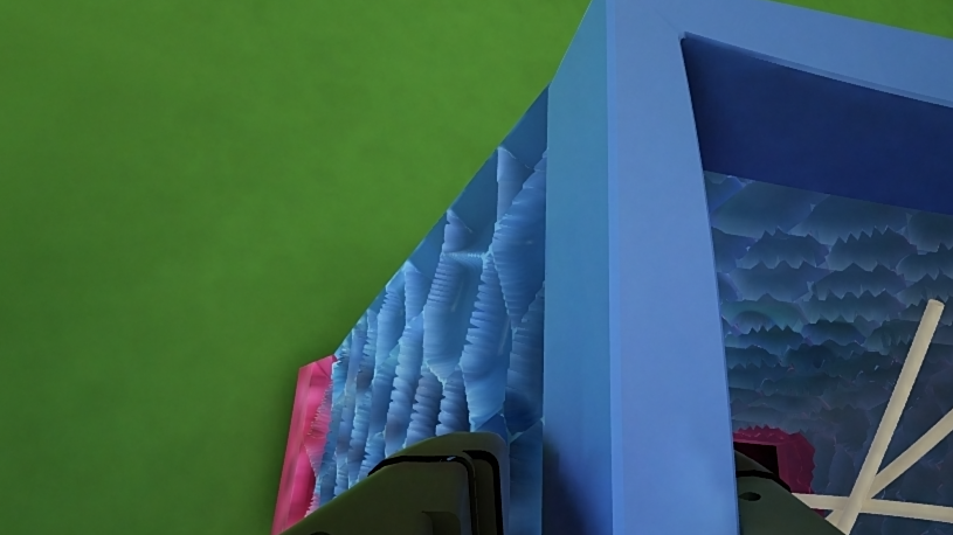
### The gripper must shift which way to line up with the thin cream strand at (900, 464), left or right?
Looks like right.

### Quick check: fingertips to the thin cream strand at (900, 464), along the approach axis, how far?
5.6 cm ahead.

